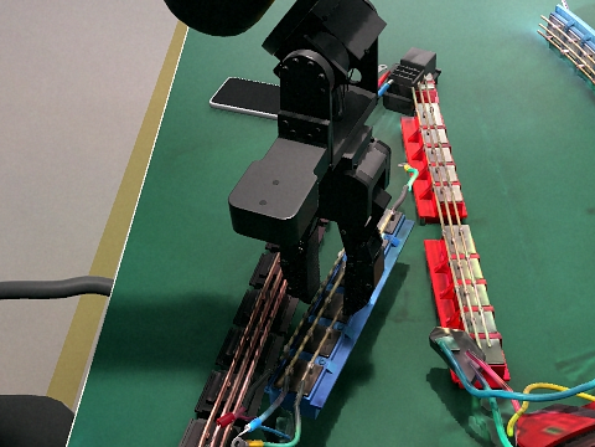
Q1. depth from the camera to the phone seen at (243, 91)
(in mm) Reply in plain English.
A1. 1161 millimetres, roughly.

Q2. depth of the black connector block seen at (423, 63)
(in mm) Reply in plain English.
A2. 1121 millimetres, roughly.

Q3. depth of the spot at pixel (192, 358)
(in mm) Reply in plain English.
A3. 818 millimetres, roughly.

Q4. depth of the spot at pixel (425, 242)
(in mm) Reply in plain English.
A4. 910 millimetres, roughly.

